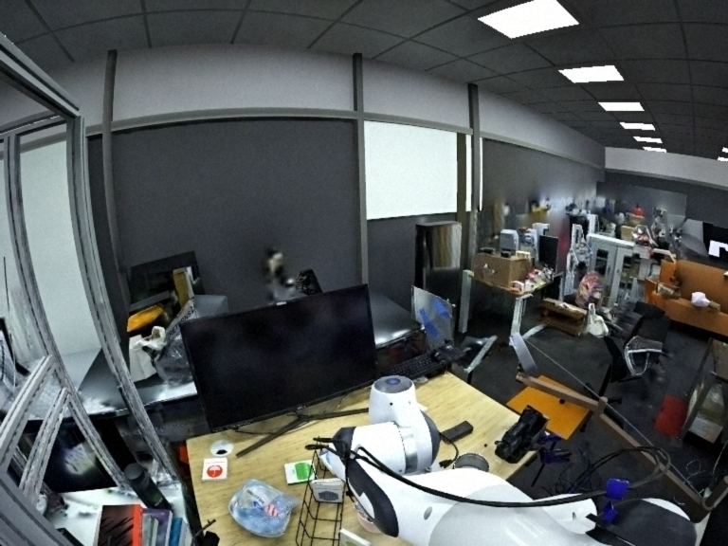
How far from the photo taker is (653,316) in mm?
1357

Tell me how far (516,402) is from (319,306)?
1926mm

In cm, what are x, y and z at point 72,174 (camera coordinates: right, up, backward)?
(-72.3, 24.3, -51.2)

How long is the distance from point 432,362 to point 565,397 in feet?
2.546

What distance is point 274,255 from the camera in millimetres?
2297

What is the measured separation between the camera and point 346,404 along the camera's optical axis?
1252 mm

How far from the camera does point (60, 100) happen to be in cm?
36.6

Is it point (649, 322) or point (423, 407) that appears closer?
point (423, 407)

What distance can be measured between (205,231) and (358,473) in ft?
6.721

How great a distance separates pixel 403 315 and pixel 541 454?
1373mm

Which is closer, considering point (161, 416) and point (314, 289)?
point (161, 416)

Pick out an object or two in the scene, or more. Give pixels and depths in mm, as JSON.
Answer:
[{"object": "black monitor", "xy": [253, 377], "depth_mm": 1035}, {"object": "black bottle", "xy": [150, 499], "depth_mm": 622}, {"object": "stacked book", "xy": [118, 519], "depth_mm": 484}]

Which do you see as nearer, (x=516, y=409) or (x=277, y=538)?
(x=277, y=538)

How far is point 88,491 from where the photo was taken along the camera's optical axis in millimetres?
642

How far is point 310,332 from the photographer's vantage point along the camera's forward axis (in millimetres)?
1138

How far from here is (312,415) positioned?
1.163 m

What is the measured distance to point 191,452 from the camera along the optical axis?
920 millimetres

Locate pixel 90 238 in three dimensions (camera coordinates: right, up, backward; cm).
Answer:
(-71.2, 9.0, -59.5)
